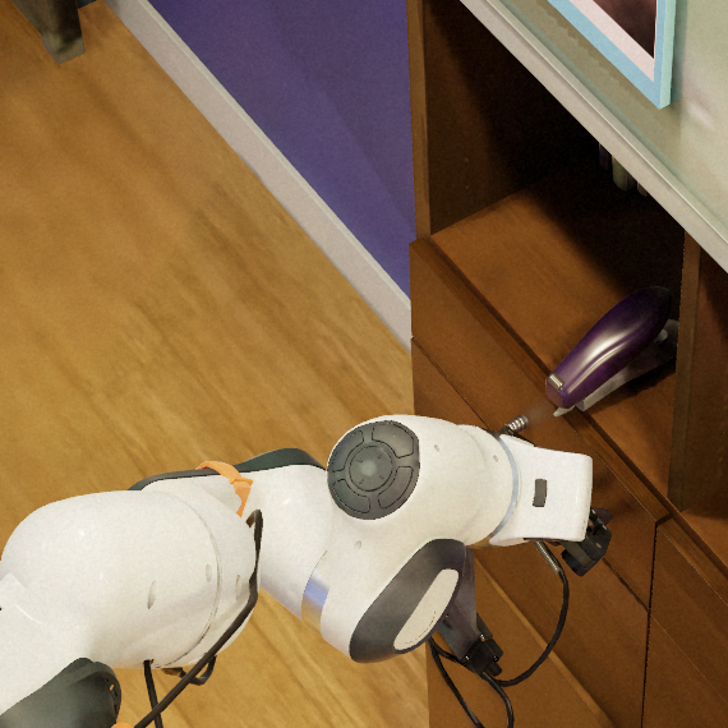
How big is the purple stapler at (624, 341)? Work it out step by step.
True size ≈ 11.4 cm
Opposite edges: (545, 389), (669, 315)
Apparent size = √((669 − 545)² + (389 − 315)²) = 144 px
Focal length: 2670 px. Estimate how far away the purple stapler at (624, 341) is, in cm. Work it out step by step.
Depth = focal length × true size ÷ apparent size = 2670 × 11.4 ÷ 144 = 211.4 cm
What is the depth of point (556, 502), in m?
1.917
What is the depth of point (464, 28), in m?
2.089
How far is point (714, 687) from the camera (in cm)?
209.8
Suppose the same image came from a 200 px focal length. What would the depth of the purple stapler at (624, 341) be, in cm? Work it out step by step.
Depth = focal length × true size ÷ apparent size = 200 × 11.4 ÷ 144 = 15.8 cm
